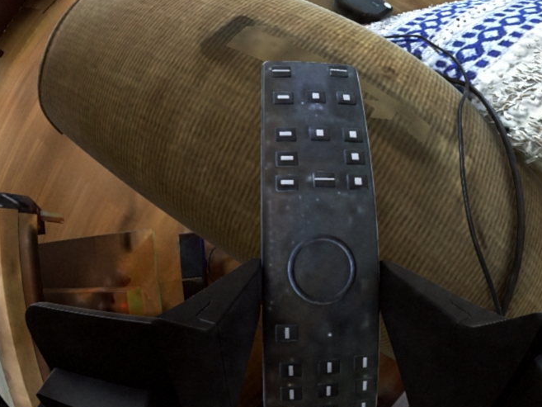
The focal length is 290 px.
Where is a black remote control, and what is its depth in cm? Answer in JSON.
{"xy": [315, 259], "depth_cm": 9.9}
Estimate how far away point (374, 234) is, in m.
0.100
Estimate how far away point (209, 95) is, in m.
0.170
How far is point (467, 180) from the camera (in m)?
0.157
